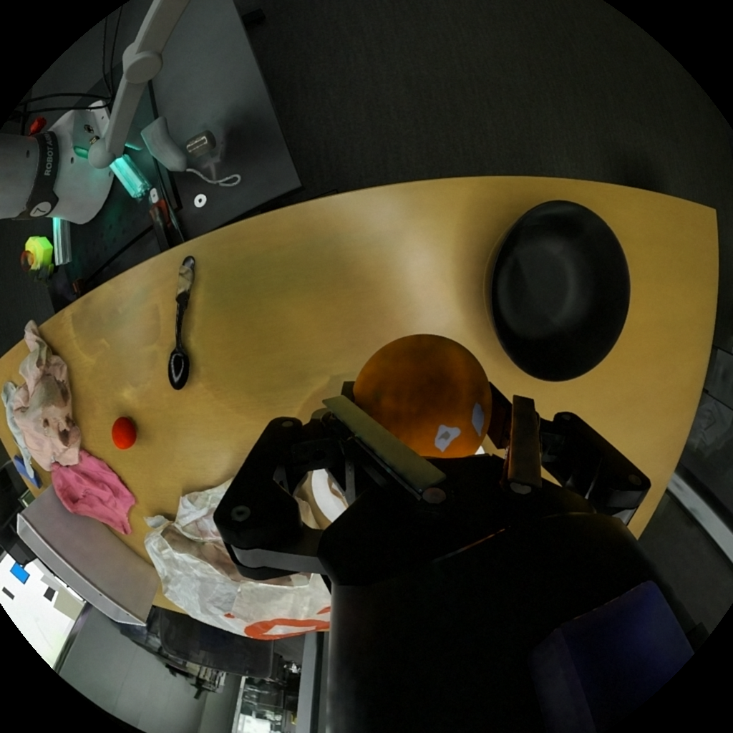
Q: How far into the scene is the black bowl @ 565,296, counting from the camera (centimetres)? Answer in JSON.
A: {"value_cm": 28.2}
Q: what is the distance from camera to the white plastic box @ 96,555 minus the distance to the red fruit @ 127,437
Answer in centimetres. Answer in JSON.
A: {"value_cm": 6.5}
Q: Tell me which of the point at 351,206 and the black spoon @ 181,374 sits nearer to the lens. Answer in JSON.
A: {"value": "point at 351,206"}
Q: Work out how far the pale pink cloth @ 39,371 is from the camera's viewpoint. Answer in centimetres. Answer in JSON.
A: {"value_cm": 25.9}
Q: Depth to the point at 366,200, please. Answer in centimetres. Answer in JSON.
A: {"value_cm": 25.7}
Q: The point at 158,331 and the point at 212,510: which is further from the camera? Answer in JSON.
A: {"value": "point at 212,510"}
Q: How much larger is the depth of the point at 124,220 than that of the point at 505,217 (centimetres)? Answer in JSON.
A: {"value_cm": 4.4}
